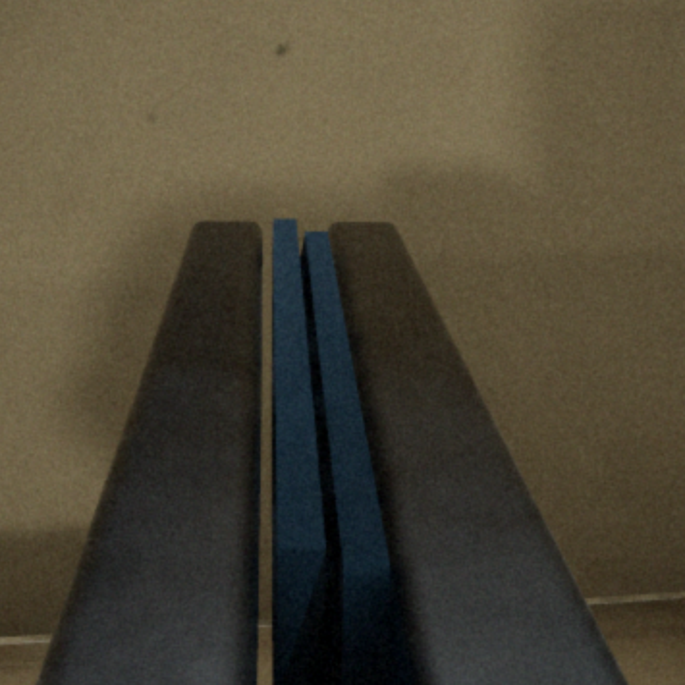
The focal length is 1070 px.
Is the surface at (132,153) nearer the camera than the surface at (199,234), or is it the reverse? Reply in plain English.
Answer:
Of the surface at (132,153) and the surface at (199,234), the camera is closer to the surface at (199,234).
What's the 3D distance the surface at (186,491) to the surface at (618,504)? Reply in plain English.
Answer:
In the real scene, the surface at (186,491) and the surface at (618,504) are separated by 15.3 cm, point to point.
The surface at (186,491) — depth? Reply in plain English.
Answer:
From the look of it, the surface at (186,491) is 4.8 cm from the camera.
